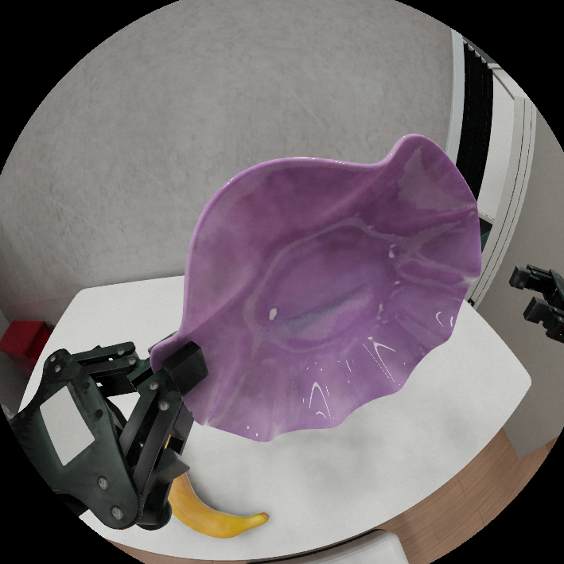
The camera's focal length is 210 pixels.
Question: Along the viewing direction, how far away is the yellow banana at 185,494?
Answer: 13.3 cm

Question: Along the viewing direction, how far away is the surface at 389,424?
Answer: 23.7 cm

Question: distance from camera to the surface at 347,60?
Answer: 29.6 cm

Question: Where along the depth axis is the surface at 398,282, counting from the camera?
Answer: 16.2 cm

Question: How far away from the viewer does the surface at 184,266 sit?
Answer: 53.4 cm

Question: How much distance separates the camera from the surface at 83,305?
Answer: 41.4 cm

Question: What's the range from the camera to the surface at 205,499?
Answer: 14.7 cm

Question: The surface at 263,258 — depth?
Answer: 11.1 cm

